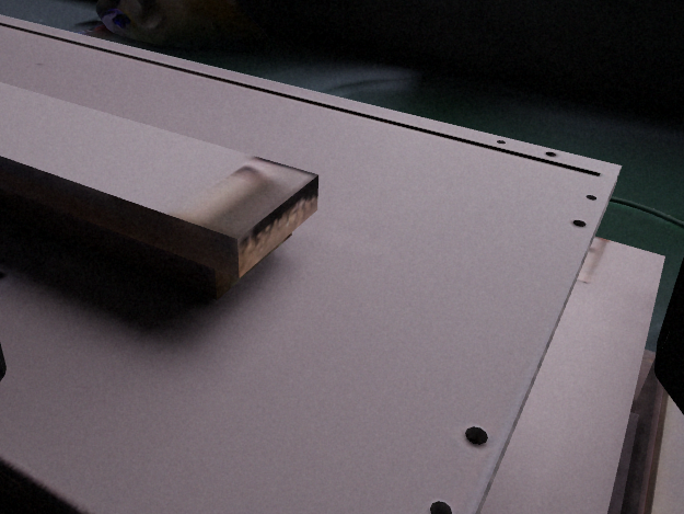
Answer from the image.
What depth would a depth sensor at the camera report for the long white board at <148, 163> in cm? Round it.
~28 cm.
Hey, which is nearer the camera, the point at <165, 163> or the point at <385, 475>?
The point at <385, 475>.
Estimate the camera's range to the point at <431, 219>. Report lengths in cm. Round it.
~33 cm.
What's the straight distance from the point at <385, 475> over to the point at <549, 435> in cm? Round it.
~24 cm.
Determine whether the point at <383, 129> or the point at <357, 458> is closer to the camera.
The point at <357, 458>.
Which is closest to the camera between the point at <549, 435> and the point at <478, 419>?
The point at <478, 419>.
